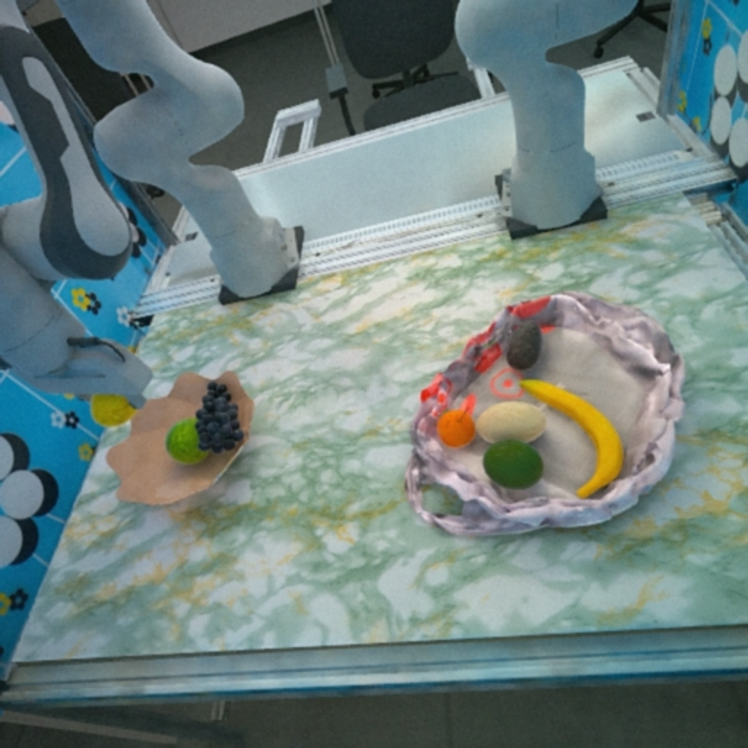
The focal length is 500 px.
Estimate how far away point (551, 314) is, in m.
0.786
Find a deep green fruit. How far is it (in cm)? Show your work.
Pixel: (510, 466)
Edge pixels: (483, 457), (543, 472)
Apparent span = √((543 − 483)² + (472 − 457)²) = 62 px
Real span ≈ 7.2 cm
Distance from the camera = focal length × real span ÷ apparent span = 500 × 7.2 ÷ 62 = 58.1 cm
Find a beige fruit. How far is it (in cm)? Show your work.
Pixel: (506, 415)
Edge pixels: (476, 422), (546, 422)
Apparent span = 546 − 476 = 70 px
Real span ≈ 8.8 cm
Distance from the camera = focal length × real span ÷ apparent span = 500 × 8.8 ÷ 70 = 62.9 cm
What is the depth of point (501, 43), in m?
0.705
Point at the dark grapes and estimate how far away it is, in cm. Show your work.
Pixel: (214, 421)
Edge pixels: (197, 420), (237, 414)
Apparent span = √((237 − 197)² + (420 − 414)²) = 40 px
Real span ≈ 6.2 cm
Distance from the camera = focal length × real span ÷ apparent span = 500 × 6.2 ÷ 40 = 77.5 cm
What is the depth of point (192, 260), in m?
1.241
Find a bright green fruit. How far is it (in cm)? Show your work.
Pixel: (180, 441)
Edge pixels: (176, 422), (192, 464)
Apparent span = √((192 − 176)² + (464 − 422)²) = 45 px
Real span ≈ 7.0 cm
Distance from the camera = focal length × real span ÷ apparent span = 500 × 7.0 ÷ 45 = 77.8 cm
